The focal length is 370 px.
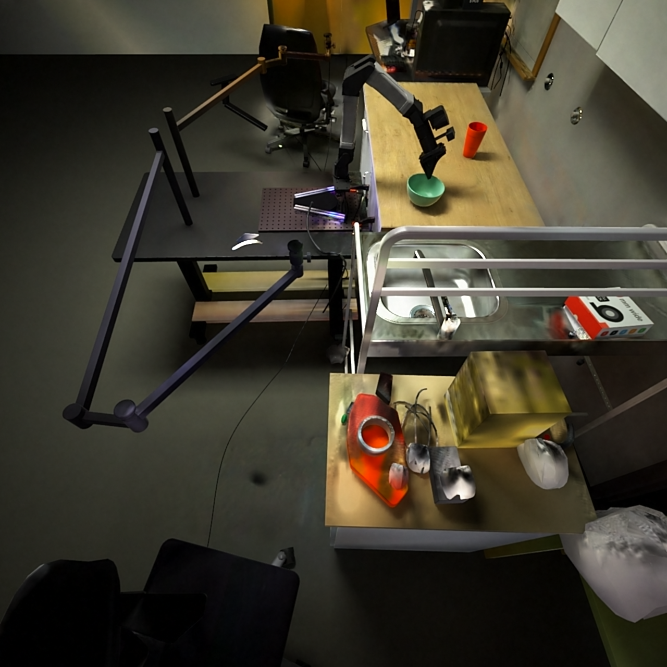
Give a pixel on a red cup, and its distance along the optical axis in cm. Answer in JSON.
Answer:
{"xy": [477, 132], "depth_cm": 160.4}

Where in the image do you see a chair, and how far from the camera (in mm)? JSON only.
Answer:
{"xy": [301, 93], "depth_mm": 2701}

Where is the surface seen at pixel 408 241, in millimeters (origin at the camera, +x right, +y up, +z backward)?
(283, 350, -1408)

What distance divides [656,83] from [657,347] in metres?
0.76

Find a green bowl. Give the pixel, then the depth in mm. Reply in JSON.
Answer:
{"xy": [426, 189], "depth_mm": 1549}

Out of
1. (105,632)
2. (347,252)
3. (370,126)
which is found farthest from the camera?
(370,126)

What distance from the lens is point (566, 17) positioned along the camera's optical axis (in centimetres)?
140.6

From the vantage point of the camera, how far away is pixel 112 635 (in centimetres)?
96.3

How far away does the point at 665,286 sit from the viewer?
4.293 ft

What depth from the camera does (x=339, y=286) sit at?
2.17 metres

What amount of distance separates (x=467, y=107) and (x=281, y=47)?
39.51 inches

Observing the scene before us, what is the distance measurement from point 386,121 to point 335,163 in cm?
55.7

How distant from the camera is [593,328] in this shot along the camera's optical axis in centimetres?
111.6

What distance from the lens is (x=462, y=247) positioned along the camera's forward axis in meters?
1.41

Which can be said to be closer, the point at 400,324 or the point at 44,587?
the point at 44,587

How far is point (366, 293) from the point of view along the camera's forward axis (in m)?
1.27

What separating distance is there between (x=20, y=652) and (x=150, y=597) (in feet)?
1.03

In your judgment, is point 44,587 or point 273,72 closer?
point 44,587

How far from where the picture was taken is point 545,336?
1.18 meters

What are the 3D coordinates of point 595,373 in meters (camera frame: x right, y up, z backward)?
(1.197, -0.182, -1.703)
